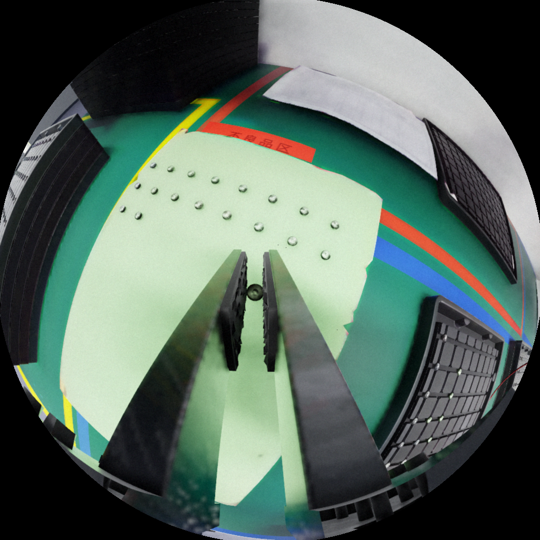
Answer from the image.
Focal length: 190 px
The estimated depth of the white sheets @ 341,98 from the camera is 0.199 metres.
The distance between the camera and the tray @ 85,169 comes out to 0.145 metres.
From the viewpoint of this photo, the spot at 85,281 is 0.141 metres away.
In the real scene, the white sheets @ 341,98 and the spot at 393,340 are separated by 0.348 metres, point to point.
Going straight from the tray @ 85,169 to the spot at 121,174 covers 0.069 metres.
